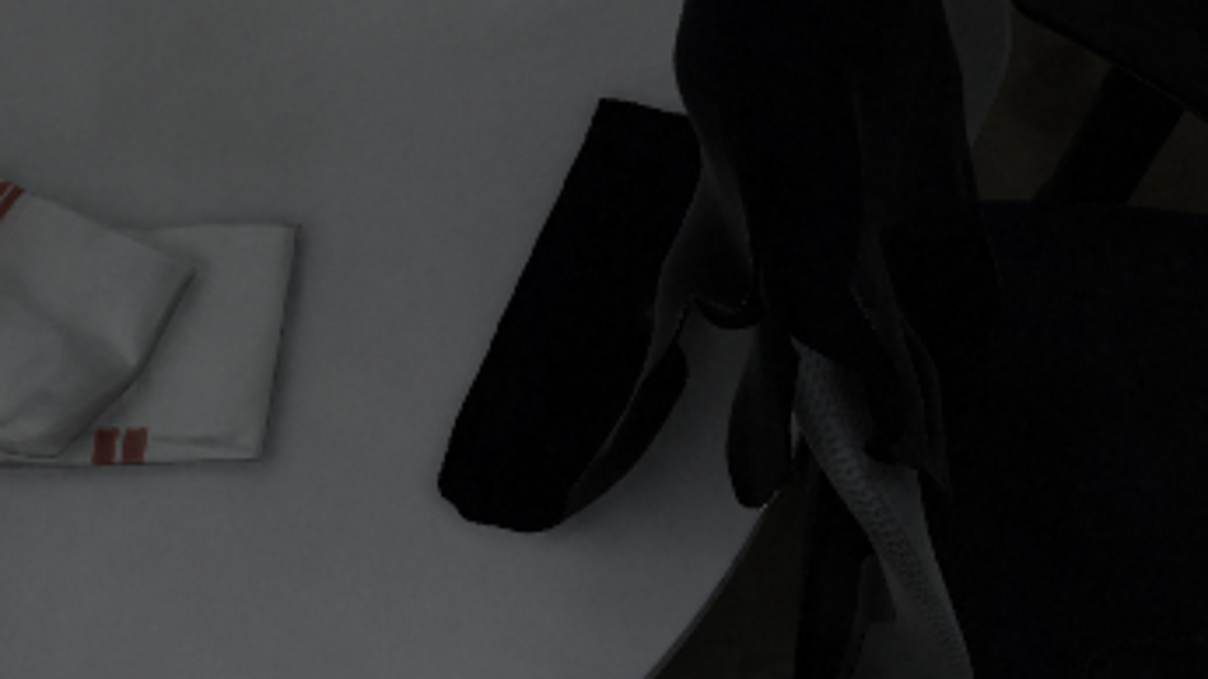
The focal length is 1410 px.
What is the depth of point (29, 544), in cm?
75.3
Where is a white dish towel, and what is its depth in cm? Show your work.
Position in the image: (113, 344)
Edge pixels: (27, 468), (84, 213)
Size in the image = √((84 − 27)² + (468 − 213)²) = 261 px
Actual size ≈ 14.5 cm
Depth = focal length × actual size ÷ size in the image = 1410 × 14.5 ÷ 261 = 78.3 cm
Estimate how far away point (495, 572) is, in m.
0.731
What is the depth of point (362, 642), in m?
0.719
